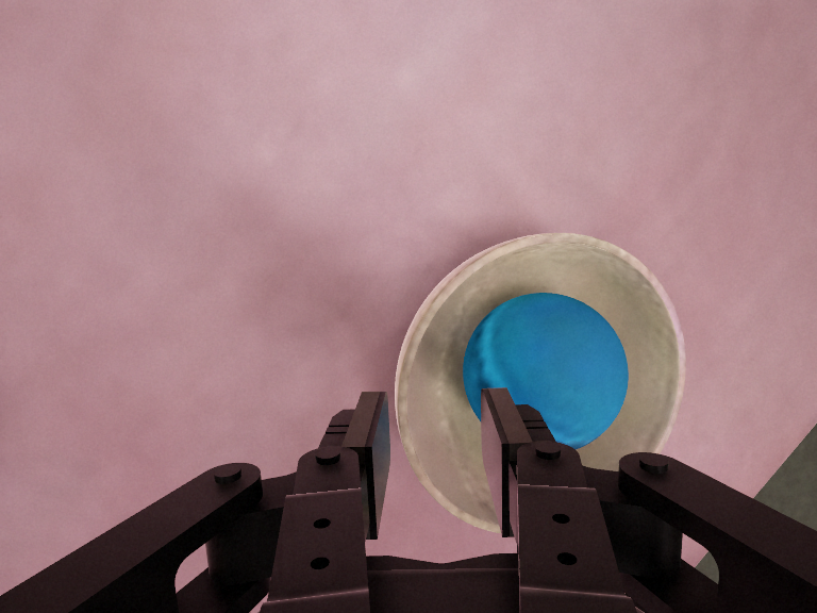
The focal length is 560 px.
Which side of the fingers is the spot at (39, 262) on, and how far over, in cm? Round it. left by 15 cm
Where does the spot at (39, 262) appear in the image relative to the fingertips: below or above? above
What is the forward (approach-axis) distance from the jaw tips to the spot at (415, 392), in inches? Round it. 3 in
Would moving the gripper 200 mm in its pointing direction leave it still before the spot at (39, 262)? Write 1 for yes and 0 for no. 0
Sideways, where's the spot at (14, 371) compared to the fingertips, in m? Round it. left by 0.16 m
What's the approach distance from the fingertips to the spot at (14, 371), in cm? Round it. 6 cm
